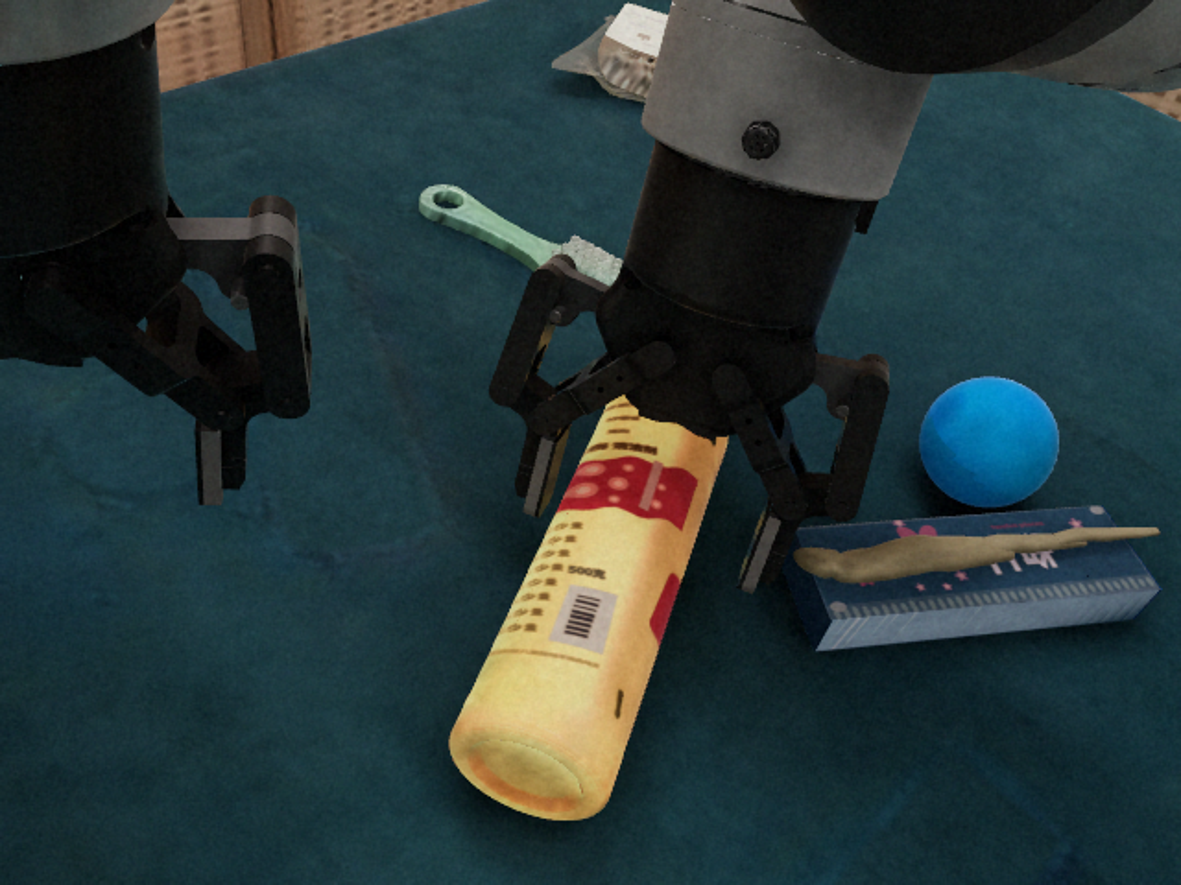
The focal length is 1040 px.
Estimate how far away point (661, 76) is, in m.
0.334
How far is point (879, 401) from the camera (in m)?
0.368
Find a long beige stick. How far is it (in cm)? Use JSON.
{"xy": [921, 561], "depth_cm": 43.5}
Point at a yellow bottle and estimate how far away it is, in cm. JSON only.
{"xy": [563, 646], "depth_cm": 35.6}
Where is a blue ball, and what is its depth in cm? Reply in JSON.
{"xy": [995, 447], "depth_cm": 47.1}
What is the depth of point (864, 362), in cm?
38.0
